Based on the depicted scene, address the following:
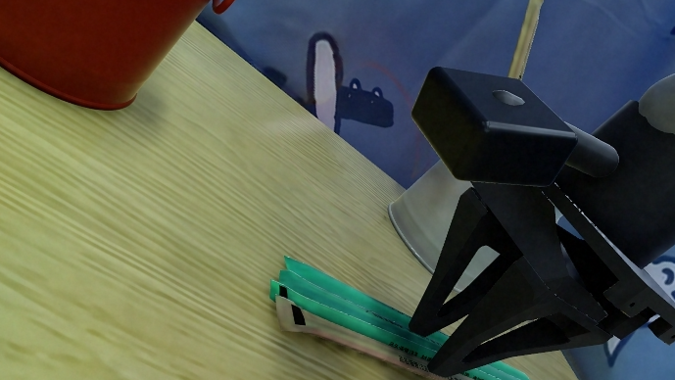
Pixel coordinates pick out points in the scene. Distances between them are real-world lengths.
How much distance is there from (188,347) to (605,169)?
0.170 m

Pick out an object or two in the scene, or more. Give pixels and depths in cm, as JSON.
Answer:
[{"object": "tan straw", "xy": [288, 310], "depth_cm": 25.1}, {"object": "green straw", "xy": [423, 354], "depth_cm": 31.6}]

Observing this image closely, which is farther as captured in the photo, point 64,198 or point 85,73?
point 85,73

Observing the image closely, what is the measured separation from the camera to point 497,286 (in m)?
0.249

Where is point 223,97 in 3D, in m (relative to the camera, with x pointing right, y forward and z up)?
(-0.075, 0.389, 0.061)

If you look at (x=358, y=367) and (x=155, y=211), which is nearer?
(x=155, y=211)

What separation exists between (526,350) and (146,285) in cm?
17.4

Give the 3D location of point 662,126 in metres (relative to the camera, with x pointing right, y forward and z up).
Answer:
(0.124, 0.229, 0.024)

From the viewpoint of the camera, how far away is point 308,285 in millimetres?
277

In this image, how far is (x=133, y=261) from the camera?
0.677ft

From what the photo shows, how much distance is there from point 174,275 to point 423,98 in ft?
0.366

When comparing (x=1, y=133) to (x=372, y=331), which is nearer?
(x=1, y=133)

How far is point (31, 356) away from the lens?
15.1 centimetres

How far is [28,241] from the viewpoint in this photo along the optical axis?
17.8 cm

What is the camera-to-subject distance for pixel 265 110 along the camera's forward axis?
43.4cm

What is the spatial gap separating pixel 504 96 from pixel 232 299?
0.128m

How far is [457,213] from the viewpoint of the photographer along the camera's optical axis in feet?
0.911

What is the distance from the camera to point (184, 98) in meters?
0.341
